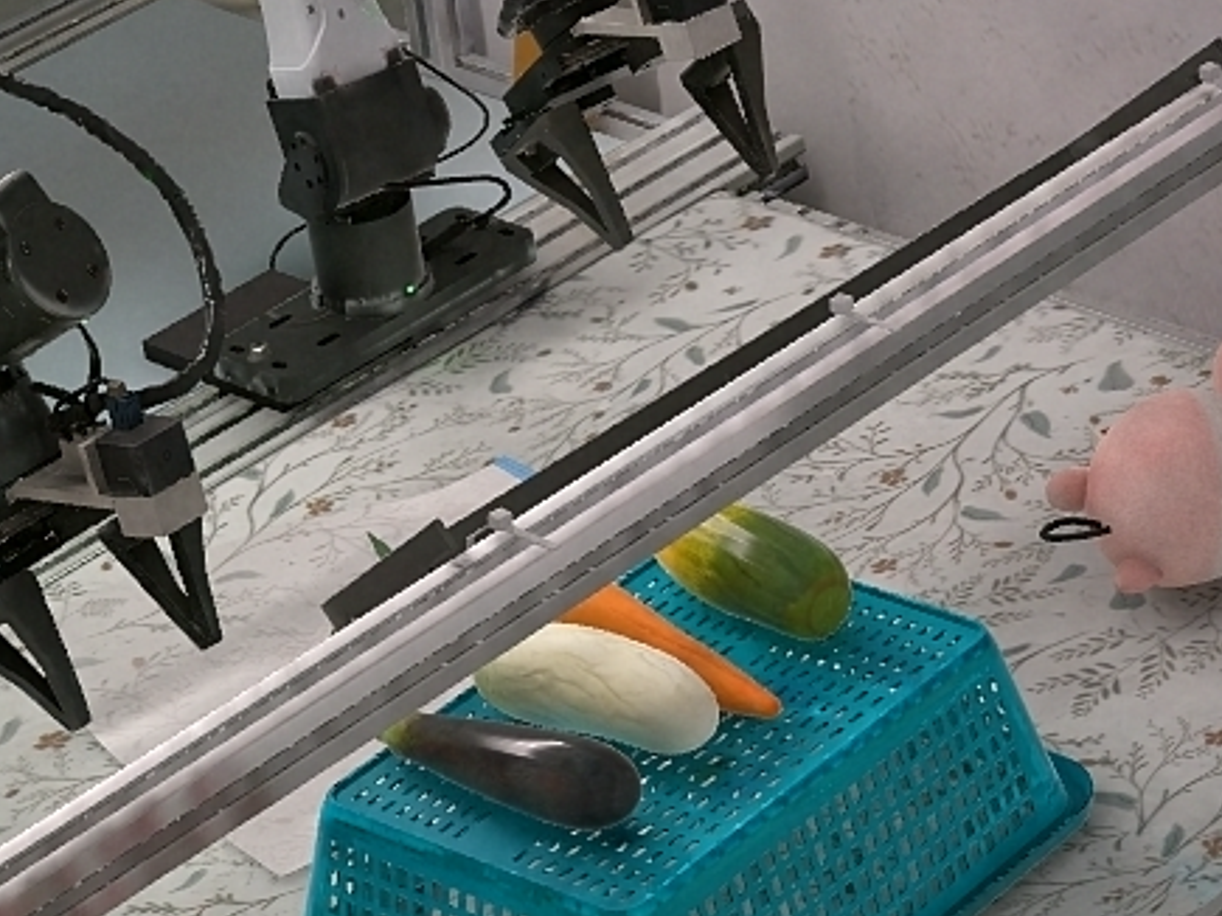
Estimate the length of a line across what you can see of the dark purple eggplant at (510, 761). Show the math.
Physical size ≈ 3.6 cm
Edge pixels: (500, 803), (520, 725)
Apparent size = √((520 − 500)² + (803 − 725)²) = 81 px
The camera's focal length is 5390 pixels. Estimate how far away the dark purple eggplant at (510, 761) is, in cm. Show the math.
Depth = focal length × physical size / apparent size = 5390 × 3.6 / 81 = 239.6 cm
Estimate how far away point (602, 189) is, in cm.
272.0
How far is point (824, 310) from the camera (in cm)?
232.3
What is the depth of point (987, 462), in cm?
290.7
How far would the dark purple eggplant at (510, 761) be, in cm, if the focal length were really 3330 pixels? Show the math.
Depth = focal length × physical size / apparent size = 3330 × 3.6 / 81 = 148.0 cm
